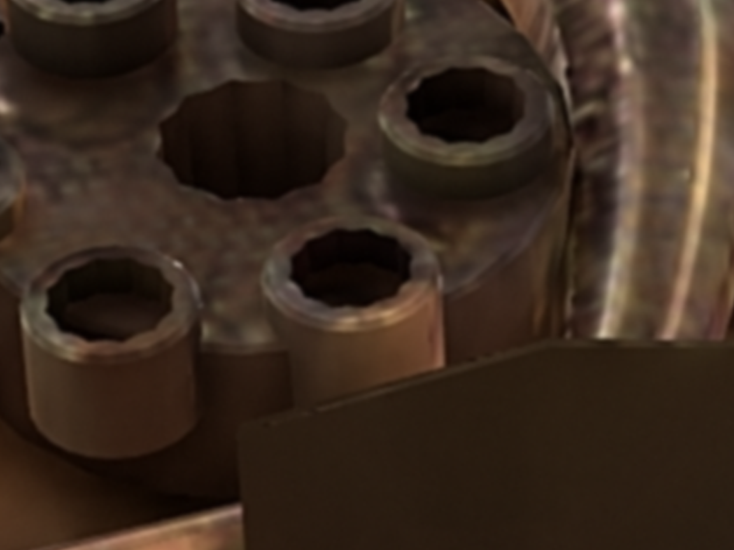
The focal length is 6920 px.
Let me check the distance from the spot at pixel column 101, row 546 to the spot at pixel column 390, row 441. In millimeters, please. 35 mm
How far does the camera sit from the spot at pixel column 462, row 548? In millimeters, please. 581 mm
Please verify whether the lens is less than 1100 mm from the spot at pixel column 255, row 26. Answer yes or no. yes
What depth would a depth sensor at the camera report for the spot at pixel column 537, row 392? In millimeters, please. 566 mm
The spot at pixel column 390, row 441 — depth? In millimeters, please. 575 mm
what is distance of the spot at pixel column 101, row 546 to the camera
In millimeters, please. 597 mm
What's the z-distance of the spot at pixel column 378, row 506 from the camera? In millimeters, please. 580 mm
